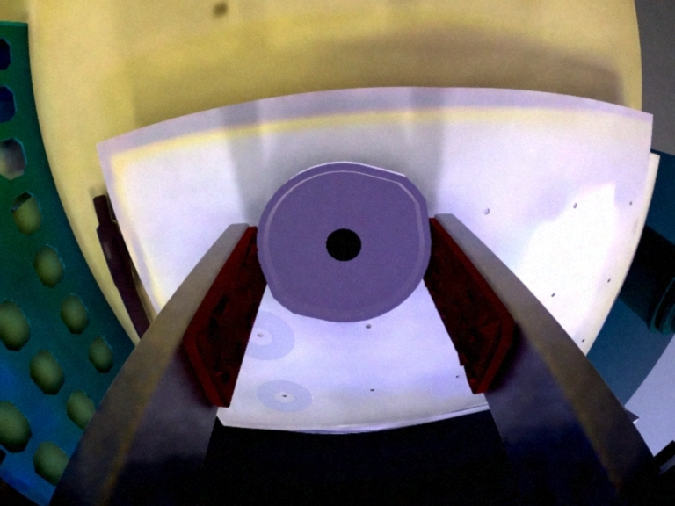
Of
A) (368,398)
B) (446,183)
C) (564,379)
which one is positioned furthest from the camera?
(368,398)

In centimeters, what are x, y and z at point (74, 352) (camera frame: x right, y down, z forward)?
(-13.4, 5.1, 10.1)

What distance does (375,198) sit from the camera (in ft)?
0.21

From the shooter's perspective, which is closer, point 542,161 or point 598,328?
point 542,161

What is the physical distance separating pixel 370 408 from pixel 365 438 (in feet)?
0.16

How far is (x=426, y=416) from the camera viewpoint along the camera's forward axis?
0.14 metres

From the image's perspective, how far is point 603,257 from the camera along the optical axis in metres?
0.10

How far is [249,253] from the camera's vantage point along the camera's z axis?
0.06 meters

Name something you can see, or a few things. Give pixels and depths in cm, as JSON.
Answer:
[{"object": "white panel", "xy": [265, 389], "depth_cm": 12.3}]

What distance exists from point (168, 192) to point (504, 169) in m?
0.10

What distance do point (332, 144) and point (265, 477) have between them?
178 mm

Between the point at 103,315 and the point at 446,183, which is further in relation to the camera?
the point at 103,315

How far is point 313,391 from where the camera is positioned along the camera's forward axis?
0.409 ft

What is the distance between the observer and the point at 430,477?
130 millimetres

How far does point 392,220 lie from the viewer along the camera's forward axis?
67 mm

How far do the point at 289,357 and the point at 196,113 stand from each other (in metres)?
0.10

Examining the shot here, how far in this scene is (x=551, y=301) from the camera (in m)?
0.10

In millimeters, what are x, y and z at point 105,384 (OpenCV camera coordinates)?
(-129, 73, 117)
